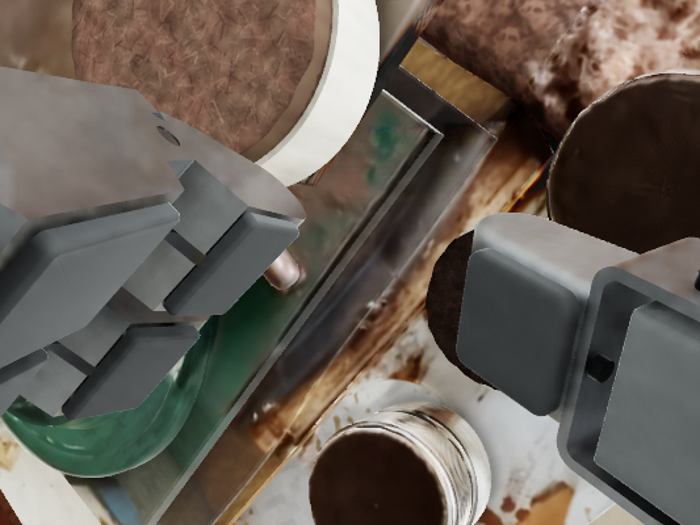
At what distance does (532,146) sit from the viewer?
1.523 ft

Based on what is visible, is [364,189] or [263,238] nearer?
[263,238]

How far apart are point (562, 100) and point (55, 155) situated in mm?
403

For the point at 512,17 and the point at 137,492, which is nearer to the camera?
the point at 512,17

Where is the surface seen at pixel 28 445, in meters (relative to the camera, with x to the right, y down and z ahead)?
(-0.251, 0.143, 0.585)

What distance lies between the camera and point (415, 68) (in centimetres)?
49.7

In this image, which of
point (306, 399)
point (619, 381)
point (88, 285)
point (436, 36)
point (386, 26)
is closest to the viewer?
point (88, 285)

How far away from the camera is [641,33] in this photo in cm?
43.0

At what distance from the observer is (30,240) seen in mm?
64

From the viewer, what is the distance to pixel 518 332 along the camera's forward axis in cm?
11.7

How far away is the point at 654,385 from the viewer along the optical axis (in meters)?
0.101

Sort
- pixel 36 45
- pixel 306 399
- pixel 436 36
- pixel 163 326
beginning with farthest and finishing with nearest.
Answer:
1. pixel 306 399
2. pixel 436 36
3. pixel 36 45
4. pixel 163 326

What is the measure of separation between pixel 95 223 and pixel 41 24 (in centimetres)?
26.5

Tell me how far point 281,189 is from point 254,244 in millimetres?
19

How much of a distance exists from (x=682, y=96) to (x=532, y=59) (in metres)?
0.155

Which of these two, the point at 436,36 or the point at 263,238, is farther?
the point at 436,36

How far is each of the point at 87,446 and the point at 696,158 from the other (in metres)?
0.459

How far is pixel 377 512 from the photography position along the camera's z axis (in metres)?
0.436

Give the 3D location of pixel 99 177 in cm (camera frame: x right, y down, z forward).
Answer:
(-2.5, -0.9, 7.6)

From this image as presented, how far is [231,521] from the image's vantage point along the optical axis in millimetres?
567

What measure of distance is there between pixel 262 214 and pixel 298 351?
417mm

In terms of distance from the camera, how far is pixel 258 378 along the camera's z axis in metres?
0.525

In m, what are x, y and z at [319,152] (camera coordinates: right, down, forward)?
(-0.009, -0.034, 0.232)
